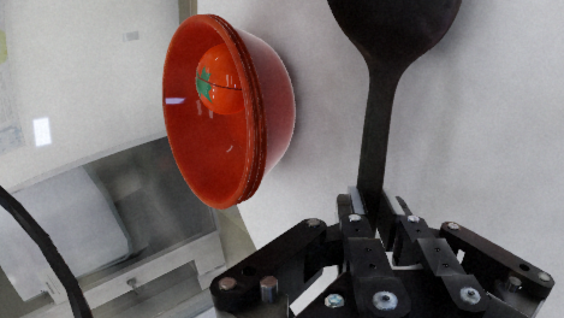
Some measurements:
Estimate how much forward motion is left before the fingertips draw even with the red bowl at pixel x=205, y=162.
A. 39.0 cm B. 6.1 cm C. 11.3 cm D. 21.0 cm
C
How far do I shift left or right to line up with the red bowl at pixel x=205, y=162?
A. right: 14.1 cm B. left: 14.1 cm
B
